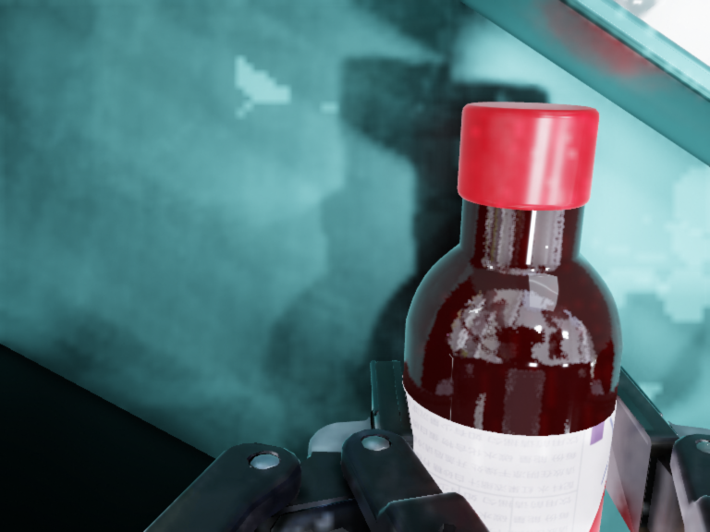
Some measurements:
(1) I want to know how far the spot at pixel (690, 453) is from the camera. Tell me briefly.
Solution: The spot at pixel (690, 453) lies at roughly 0.119 metres from the camera.
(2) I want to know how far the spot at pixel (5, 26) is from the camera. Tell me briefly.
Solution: The spot at pixel (5, 26) lies at roughly 0.154 metres from the camera.
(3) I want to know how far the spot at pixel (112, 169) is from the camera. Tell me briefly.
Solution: The spot at pixel (112, 169) lies at roughly 0.162 metres from the camera.
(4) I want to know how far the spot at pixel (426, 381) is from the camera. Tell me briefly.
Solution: The spot at pixel (426, 381) lies at roughly 0.138 metres from the camera.
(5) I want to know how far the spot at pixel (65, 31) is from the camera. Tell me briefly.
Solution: The spot at pixel (65, 31) lies at roughly 0.154 metres from the camera.
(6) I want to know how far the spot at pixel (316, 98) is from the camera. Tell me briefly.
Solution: The spot at pixel (316, 98) lies at roughly 0.157 metres from the camera.
